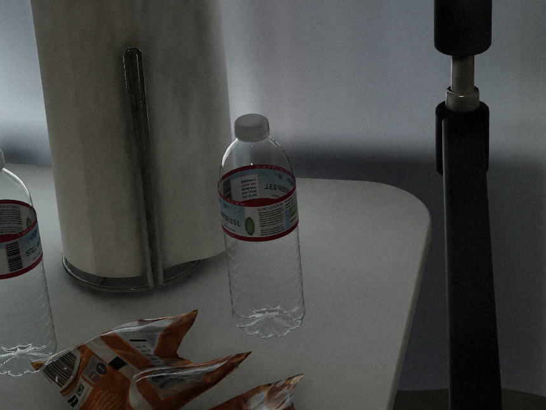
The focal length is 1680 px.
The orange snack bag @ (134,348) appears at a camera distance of 1.33 m.
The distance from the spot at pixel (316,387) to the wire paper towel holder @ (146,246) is 0.21 m.
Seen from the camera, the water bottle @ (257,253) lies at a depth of 1.37 m.
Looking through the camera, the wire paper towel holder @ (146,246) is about 1.47 m away.
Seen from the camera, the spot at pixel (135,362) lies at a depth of 1.32 m.
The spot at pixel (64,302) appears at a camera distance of 1.49 m.
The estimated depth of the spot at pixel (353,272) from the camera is 1.51 m.
